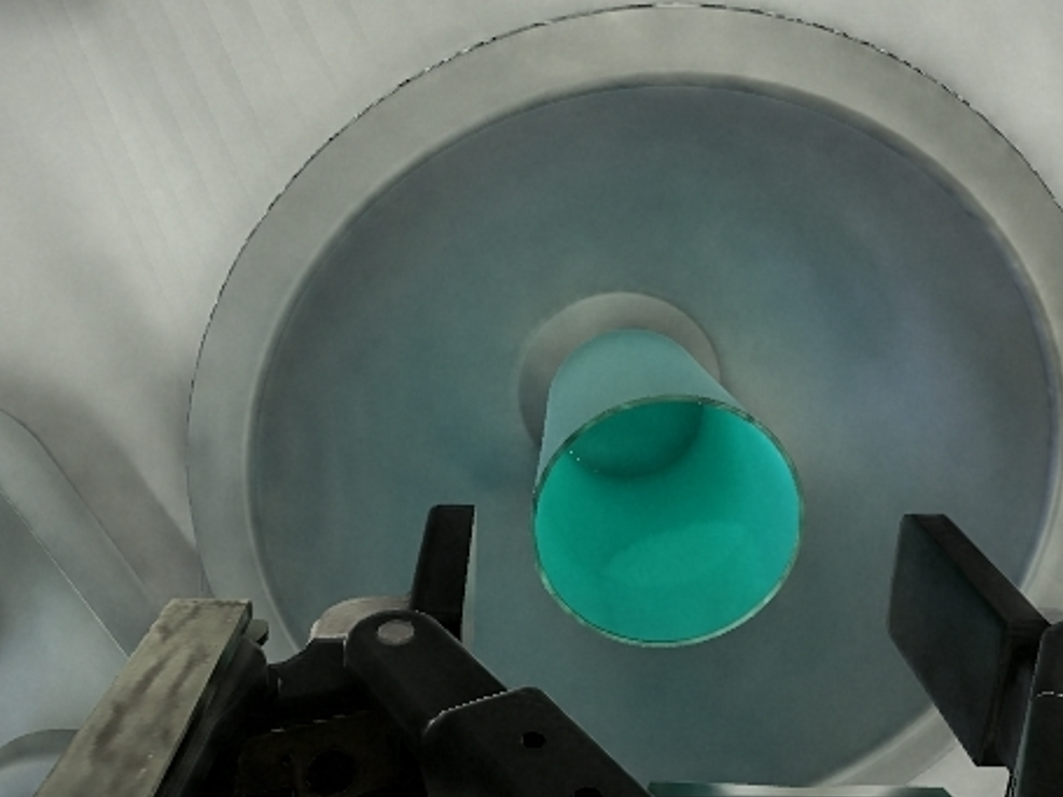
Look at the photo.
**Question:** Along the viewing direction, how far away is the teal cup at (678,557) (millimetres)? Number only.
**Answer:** 214

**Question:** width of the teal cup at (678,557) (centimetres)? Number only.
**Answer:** 5.9

